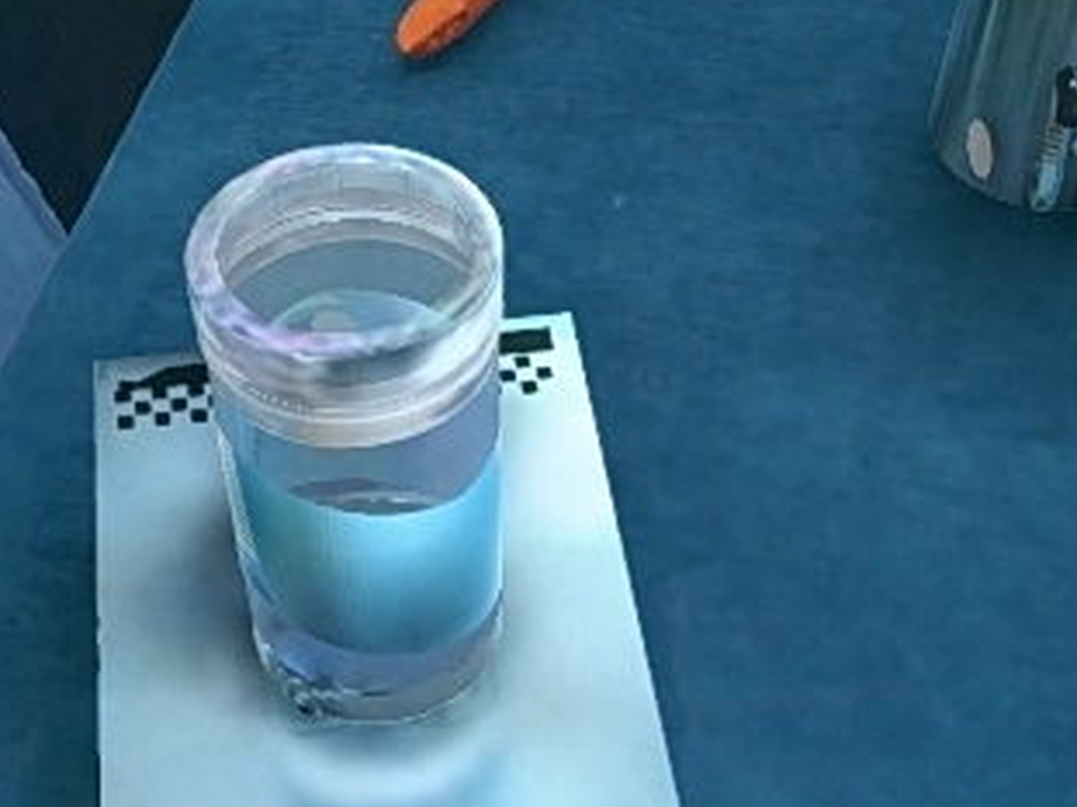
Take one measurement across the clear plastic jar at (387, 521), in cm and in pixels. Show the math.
Actual size ~ 5.2 cm
Edges: (236, 535), (501, 511)
Size in the image = sqrt((501 - 236)**2 + (535 - 511)**2) = 266 px
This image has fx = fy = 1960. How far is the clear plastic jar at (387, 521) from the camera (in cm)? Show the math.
Distance from the camera = focal length * actual size / size in the image = 1960 * 5.2 / 266 = 38.3 cm
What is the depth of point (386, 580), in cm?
37.3
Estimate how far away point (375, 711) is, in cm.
40.8
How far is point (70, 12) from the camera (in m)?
0.854
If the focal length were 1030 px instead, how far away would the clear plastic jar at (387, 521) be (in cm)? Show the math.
Distance from the camera = focal length * actual size / size in the image = 1030 * 5.2 / 266 = 20.1 cm
